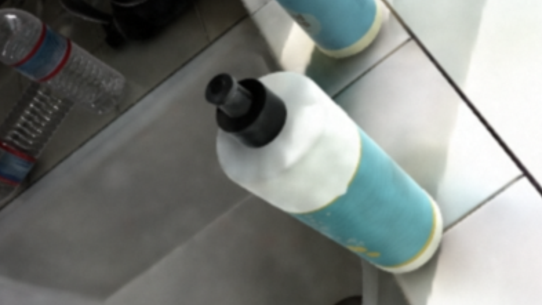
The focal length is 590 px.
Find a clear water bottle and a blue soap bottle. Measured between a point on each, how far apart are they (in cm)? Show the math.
Clear water bottle: pixel (83, 82), depth: about 72.8 cm
Blue soap bottle: pixel (335, 188), depth: about 28.7 cm
Difference in the image plane: about 32.6 cm
Depth difference = 72.8 - 28.7 = 44.1 cm
Distance = sqrt(difference in the image plane^2 + depth difference^2) = sqrt(32.6^2 + 44.1^2) = 54.8 cm
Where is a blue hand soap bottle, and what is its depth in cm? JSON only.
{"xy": [313, 0], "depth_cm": 44.9}
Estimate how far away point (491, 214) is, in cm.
39.1
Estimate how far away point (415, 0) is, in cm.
50.7
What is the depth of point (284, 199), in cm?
28.0
